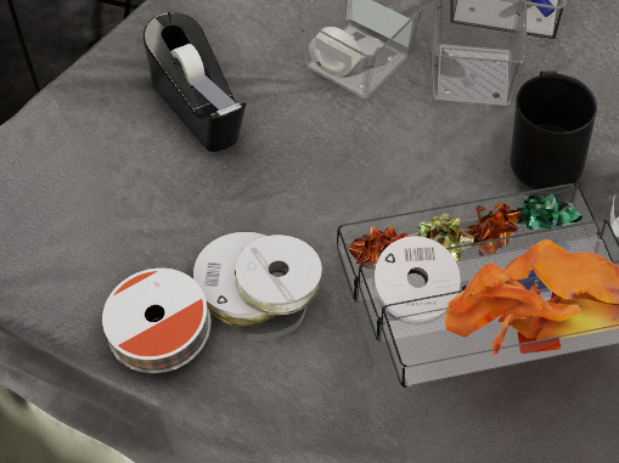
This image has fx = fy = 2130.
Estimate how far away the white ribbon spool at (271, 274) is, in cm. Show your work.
Real span ≈ 8.1 cm
Edge pixels: (235, 274), (320, 274)
Span in the image = 320 - 235 = 85 px
Depth = focal length * real span / span in the image = 2130 * 8.1 / 85 = 203.0 cm
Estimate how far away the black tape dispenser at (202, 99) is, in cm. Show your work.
Real span ≈ 16.3 cm
Edge pixels: (153, 17), (230, 146)
Span in the image = sqrt((230 - 153)^2 + (146 - 17)^2) = 150 px
Depth = focal length * real span / span in the image = 2130 * 16.3 / 150 = 231.5 cm
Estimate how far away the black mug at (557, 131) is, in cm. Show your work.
Real span ≈ 7.9 cm
Edge pixels: (513, 127), (590, 135)
Span in the image = sqrt((590 - 513)^2 + (135 - 127)^2) = 77 px
Depth = focal length * real span / span in the image = 2130 * 7.9 / 77 = 218.5 cm
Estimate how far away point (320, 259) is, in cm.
211.9
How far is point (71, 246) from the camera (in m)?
2.104
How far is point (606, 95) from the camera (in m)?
2.312
